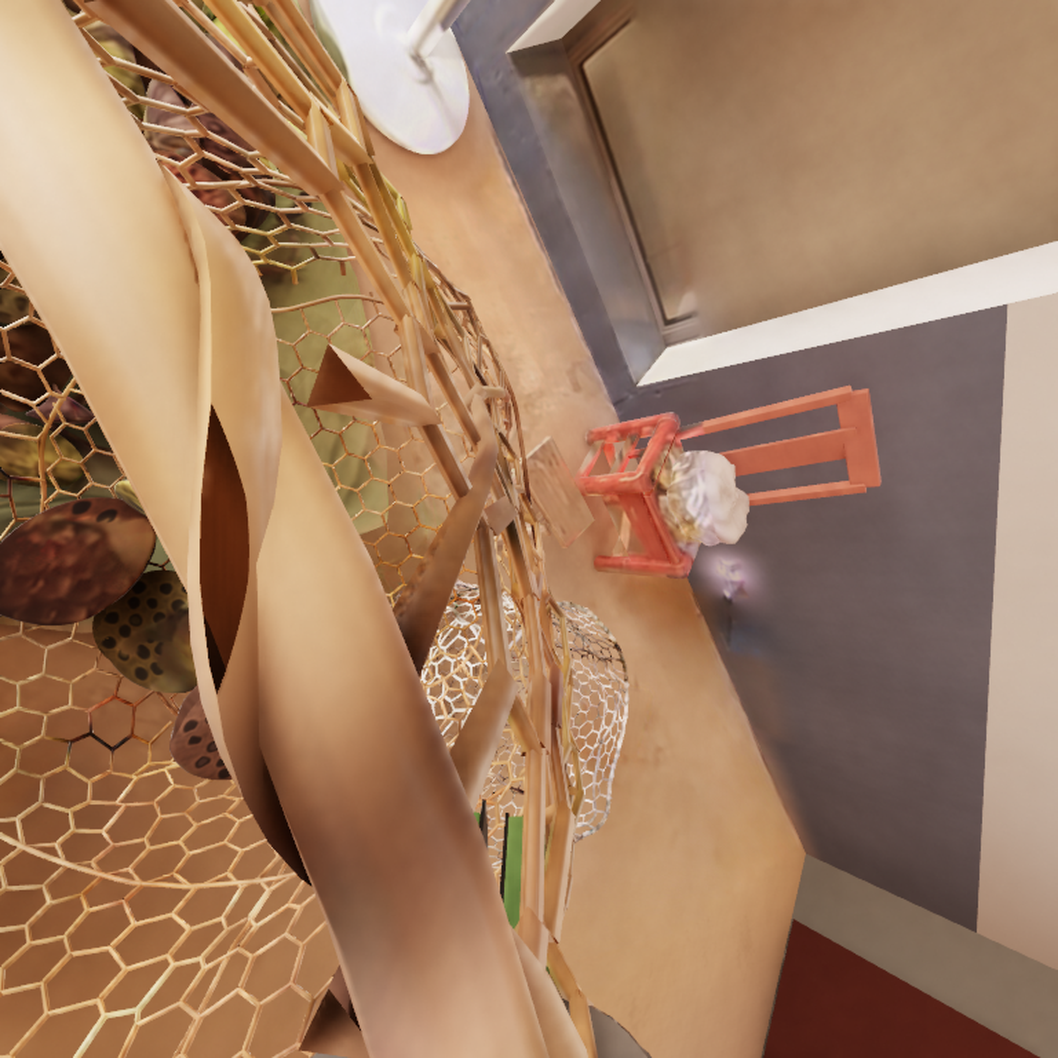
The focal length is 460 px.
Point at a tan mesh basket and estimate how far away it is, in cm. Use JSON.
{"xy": [325, 734], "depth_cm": 1.6}
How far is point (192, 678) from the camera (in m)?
0.416
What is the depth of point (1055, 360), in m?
0.920
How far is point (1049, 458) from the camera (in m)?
1.035
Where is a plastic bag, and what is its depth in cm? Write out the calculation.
Pixel: (696, 492)
Opposite edges: (708, 451), (708, 545)
Apparent span = 545 - 451 = 94 px
Physical span: about 26.2 cm
Distance = focal length * physical span / apparent span = 460 * 26.2 / 94 = 128.2 cm
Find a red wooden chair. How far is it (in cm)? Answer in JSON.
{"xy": [674, 557], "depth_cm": 132.0}
